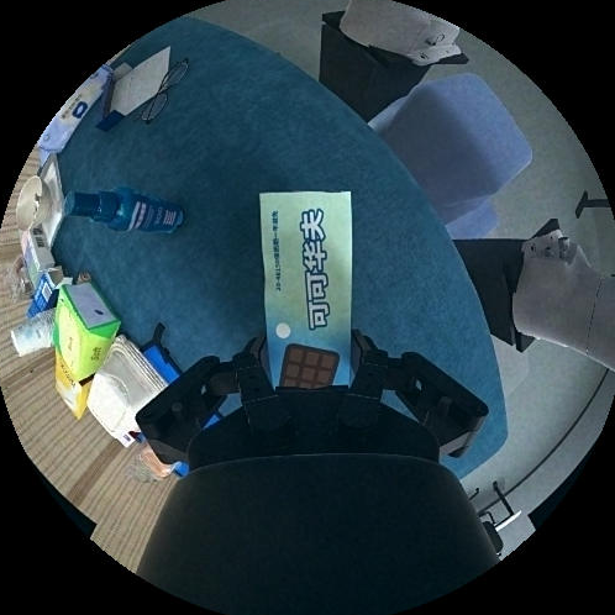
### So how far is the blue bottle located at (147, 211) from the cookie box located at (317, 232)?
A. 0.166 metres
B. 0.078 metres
A.

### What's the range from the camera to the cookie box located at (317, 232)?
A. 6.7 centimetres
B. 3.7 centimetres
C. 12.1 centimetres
C.

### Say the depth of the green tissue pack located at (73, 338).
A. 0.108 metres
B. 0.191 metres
B.

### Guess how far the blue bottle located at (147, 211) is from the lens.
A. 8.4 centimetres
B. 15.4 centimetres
B.

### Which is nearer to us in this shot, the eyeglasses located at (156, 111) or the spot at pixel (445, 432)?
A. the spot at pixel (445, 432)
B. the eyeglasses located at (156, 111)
A.

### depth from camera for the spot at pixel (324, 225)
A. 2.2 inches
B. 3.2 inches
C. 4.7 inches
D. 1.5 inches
C.

